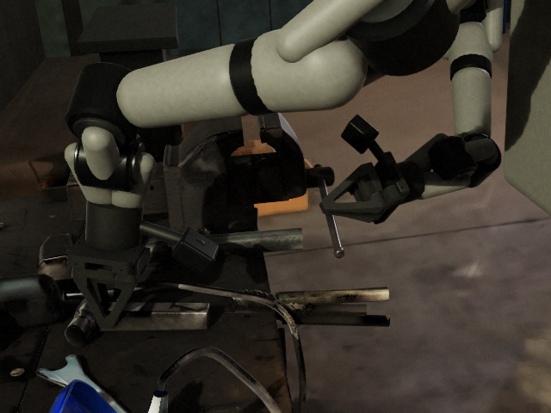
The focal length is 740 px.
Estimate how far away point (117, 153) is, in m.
0.69
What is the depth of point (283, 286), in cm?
270.4
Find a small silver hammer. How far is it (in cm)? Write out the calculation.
Pixel: (196, 316)
Opposite edges: (69, 324), (209, 305)
Size in pixels = √((209 − 69)² + (324 − 305)²) = 141 px
Real size ≈ 14.7 cm
Depth = focal length × real size ÷ size in pixels = 740 × 14.7 ÷ 141 = 77.1 cm
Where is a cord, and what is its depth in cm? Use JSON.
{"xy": [255, 386], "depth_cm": 57.0}
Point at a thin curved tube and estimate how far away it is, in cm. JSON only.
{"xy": [289, 320], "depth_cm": 83.2}
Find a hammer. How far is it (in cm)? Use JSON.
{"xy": [258, 242], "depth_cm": 96.8}
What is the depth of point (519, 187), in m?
0.91
